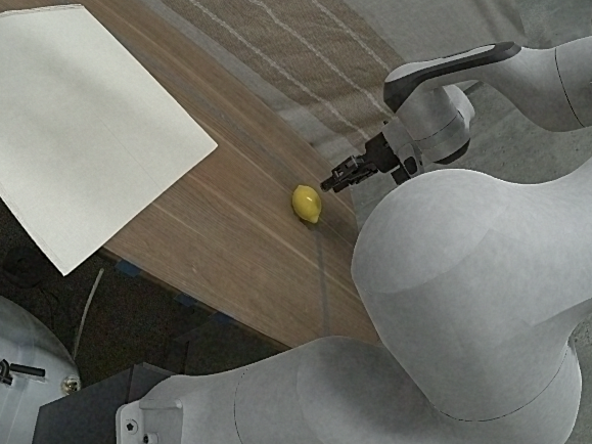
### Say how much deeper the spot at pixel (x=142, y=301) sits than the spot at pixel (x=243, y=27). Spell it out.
Forty-seven centimetres

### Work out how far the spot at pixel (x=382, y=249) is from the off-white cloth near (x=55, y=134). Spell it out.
Forty-six centimetres

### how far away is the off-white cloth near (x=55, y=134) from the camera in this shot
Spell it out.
Forty-two centimetres

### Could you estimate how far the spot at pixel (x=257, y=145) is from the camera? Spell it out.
Eighty-eight centimetres

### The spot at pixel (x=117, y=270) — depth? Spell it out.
One hundred thirty-five centimetres

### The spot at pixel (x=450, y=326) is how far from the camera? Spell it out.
Fifteen centimetres

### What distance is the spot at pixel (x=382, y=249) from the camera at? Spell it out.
Seventeen centimetres

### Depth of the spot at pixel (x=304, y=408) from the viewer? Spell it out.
Twenty-three centimetres

